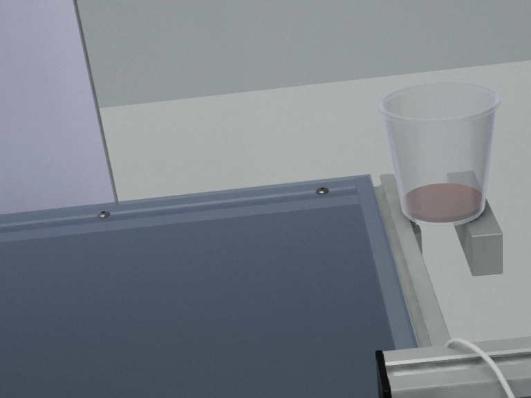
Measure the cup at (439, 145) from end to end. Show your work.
True size ≈ 10.1 cm
Opposite edges: (439, 81), (439, 226)
Size in the image = 226 - 81 = 145 px
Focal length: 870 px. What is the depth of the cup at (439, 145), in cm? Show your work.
Distance from the camera = focal length * true size / size in the image = 870 * 10.1 / 145 = 60.6 cm
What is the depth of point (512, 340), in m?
0.388
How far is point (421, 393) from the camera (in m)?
0.366
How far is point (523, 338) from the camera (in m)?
0.388
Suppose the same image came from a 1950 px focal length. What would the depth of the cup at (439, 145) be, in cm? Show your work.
Distance from the camera = focal length * true size / size in the image = 1950 * 10.1 / 145 = 135.8 cm
